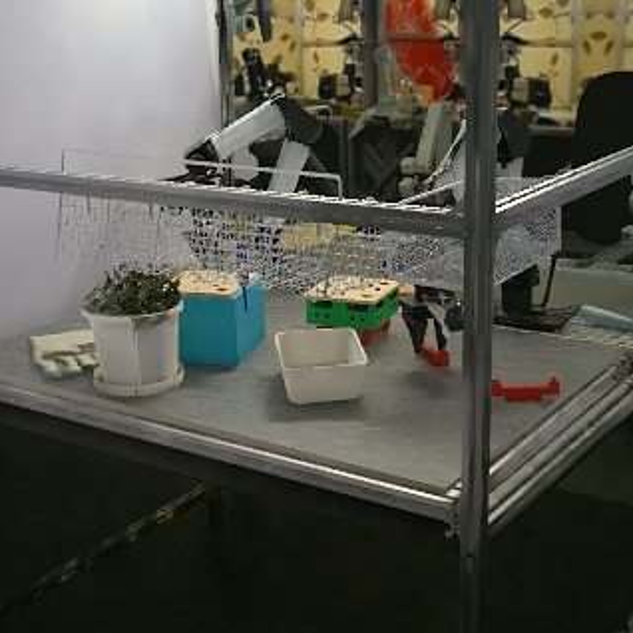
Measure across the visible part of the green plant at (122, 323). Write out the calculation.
Actual size ≈ 14.9 cm
Edges: (89, 323), (176, 323)
Apparent size = 176 - 89 = 87 px
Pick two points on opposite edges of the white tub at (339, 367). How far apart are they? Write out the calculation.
Actual size ≈ 15.1 cm
Edges: (282, 368), (367, 361)
Apparent size = sqrt((367 - 282)^2 + (368 - 361)^2) = 85 px
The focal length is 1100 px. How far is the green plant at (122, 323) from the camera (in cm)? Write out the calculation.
Distance from the camera = focal length * actual size / apparent size = 1100 * 14.9 / 87 = 188.4 cm
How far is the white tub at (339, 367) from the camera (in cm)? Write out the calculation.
Distance from the camera = focal length * actual size / apparent size = 1100 * 15.1 / 85 = 195.4 cm
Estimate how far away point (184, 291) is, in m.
2.02
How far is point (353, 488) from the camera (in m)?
1.60
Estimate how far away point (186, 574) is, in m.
2.83
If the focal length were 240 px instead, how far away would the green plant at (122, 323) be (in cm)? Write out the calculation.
Distance from the camera = focal length * actual size / apparent size = 240 * 14.9 / 87 = 41.1 cm
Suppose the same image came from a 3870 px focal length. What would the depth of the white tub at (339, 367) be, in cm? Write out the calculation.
Distance from the camera = focal length * actual size / apparent size = 3870 * 15.1 / 85 = 687.5 cm
